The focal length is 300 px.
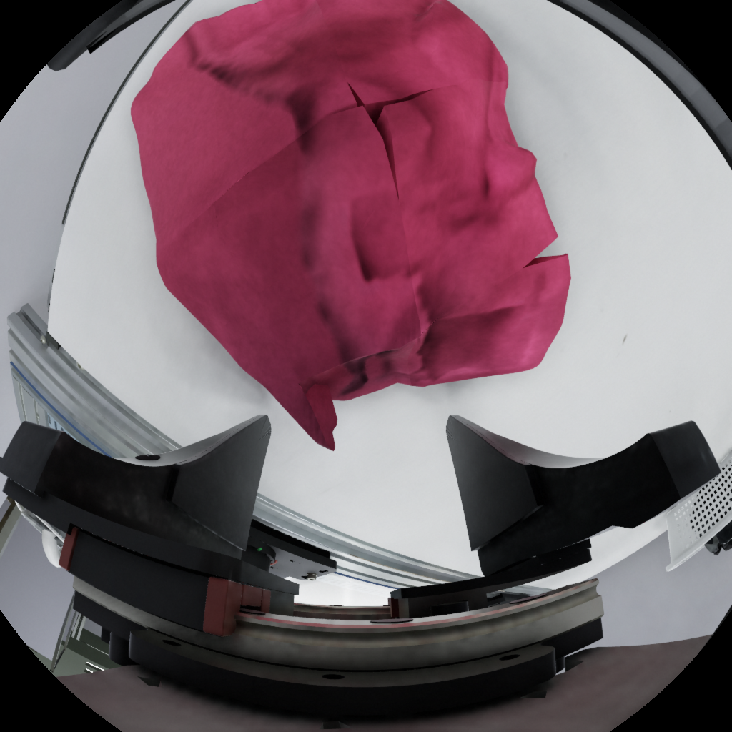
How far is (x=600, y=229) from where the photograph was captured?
10.7cm

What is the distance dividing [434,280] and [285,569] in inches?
13.12

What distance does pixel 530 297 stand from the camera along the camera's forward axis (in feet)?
0.317

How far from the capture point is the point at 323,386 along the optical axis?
12.0 cm

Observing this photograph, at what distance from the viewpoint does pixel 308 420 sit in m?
0.106

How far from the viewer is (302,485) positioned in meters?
0.210

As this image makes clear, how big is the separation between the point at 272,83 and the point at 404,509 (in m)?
0.270

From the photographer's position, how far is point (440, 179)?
6.9cm

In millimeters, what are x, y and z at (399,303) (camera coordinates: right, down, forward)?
(10, -19, 89)

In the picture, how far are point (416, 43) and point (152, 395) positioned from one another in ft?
0.738

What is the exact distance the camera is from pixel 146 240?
4.45 inches

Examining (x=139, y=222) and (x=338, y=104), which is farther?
(x=139, y=222)

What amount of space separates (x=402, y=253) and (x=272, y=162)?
0.143ft

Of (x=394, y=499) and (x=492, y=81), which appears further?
(x=394, y=499)

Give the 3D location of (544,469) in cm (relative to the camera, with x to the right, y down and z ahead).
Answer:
(4.7, 2.7, 6.7)

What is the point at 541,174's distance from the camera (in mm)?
97

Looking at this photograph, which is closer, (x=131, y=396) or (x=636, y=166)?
(x=636, y=166)
